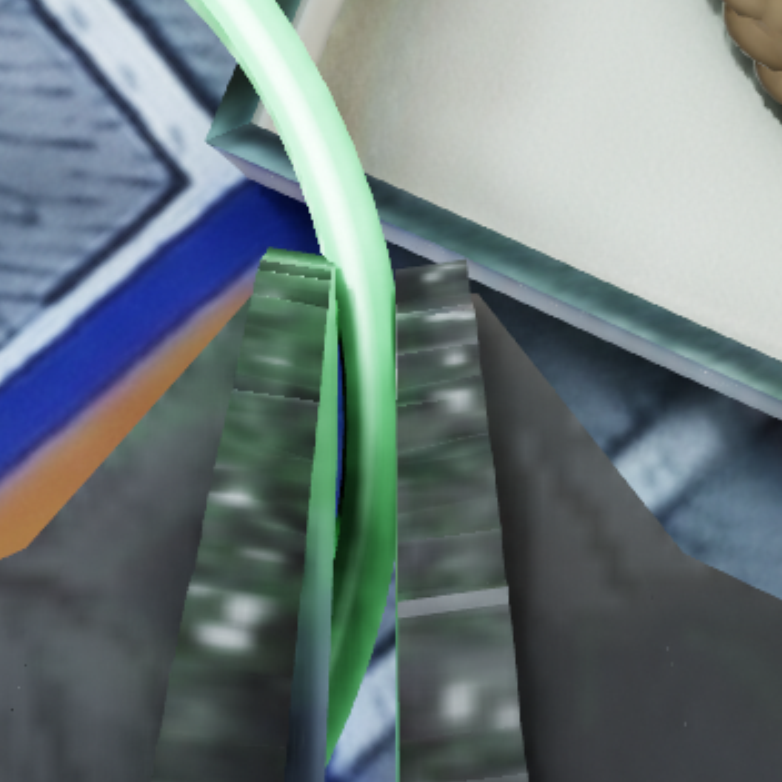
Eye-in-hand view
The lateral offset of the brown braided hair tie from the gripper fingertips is 1.2 inches to the right.
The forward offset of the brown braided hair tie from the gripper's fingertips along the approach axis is 2.2 inches.
